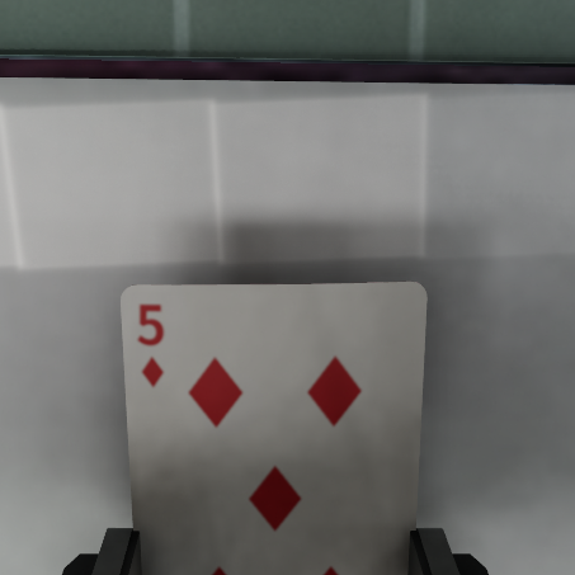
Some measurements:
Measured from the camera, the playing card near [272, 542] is 176 mm away.
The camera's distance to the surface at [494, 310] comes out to 197 mm.
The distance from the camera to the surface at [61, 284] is 192 mm.
